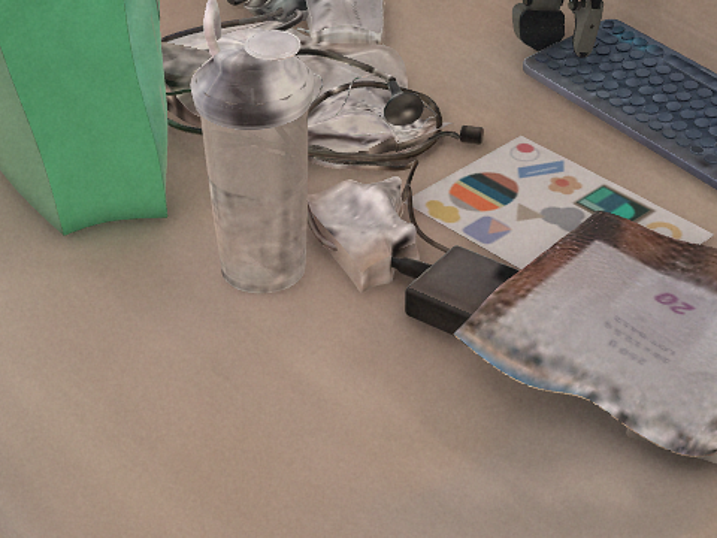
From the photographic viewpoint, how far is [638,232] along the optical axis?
4.655ft

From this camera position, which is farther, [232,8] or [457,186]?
[232,8]

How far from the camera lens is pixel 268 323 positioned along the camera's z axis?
4.467ft

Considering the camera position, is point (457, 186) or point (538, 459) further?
point (457, 186)

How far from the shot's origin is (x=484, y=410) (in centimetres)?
127.5

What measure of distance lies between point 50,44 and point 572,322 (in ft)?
1.513

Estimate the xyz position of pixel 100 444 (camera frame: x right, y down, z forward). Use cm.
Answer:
(-19.0, 12.9, 125.1)

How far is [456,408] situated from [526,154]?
1.156ft

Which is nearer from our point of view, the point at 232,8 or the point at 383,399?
the point at 383,399

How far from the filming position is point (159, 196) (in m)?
1.458

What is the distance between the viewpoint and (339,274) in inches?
55.60

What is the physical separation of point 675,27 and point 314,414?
0.687m

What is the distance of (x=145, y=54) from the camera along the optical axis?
1379 mm

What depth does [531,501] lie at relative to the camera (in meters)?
1.198

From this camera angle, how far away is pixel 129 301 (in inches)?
54.61

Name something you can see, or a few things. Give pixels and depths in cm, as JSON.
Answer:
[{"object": "small crumpled packet", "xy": [383, 232], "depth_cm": 141.2}, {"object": "clear plastic drinking bottle", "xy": [245, 239], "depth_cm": 135.4}, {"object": "blue keyboard", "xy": [705, 127], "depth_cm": 156.1}]

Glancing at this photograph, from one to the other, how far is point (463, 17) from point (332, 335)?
0.534 meters

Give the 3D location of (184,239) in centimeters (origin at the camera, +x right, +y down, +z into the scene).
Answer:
(-14.9, -2.5, 145.4)
